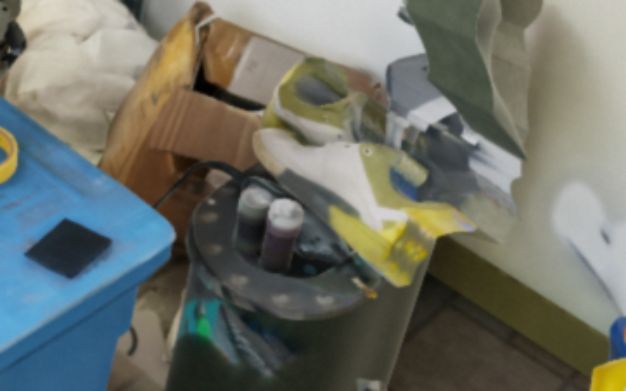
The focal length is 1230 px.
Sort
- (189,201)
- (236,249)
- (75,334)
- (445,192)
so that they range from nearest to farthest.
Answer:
(75,334) → (236,249) → (445,192) → (189,201)

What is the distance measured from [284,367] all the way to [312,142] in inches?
11.32

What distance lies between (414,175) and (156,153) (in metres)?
0.514

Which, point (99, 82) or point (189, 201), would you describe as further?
point (99, 82)

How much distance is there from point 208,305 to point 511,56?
0.496m

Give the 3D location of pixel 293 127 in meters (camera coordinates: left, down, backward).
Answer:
(0.025, -0.086, -1.532)

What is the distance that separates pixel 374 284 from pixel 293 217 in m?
0.129

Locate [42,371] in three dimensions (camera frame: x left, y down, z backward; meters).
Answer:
(0.254, 0.165, -1.151)

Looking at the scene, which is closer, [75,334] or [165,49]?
[75,334]

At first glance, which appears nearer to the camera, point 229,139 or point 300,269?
point 300,269

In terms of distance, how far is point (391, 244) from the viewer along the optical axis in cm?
134.4

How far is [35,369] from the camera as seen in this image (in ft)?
3.735

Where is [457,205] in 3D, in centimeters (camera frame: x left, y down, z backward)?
(-17.9, 1.2, -152.2)

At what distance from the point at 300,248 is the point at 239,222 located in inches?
2.90

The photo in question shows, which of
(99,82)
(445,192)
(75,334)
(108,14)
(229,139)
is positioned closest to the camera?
(75,334)

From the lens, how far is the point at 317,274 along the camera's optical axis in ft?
4.610

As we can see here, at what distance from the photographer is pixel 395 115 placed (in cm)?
143.1

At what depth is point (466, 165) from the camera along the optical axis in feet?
5.356

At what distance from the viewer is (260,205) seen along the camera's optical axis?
1.352 metres

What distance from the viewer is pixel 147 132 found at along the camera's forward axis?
180.2cm

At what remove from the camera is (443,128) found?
1.573 m

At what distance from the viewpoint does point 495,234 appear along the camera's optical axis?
1573 mm

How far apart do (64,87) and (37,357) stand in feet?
2.973
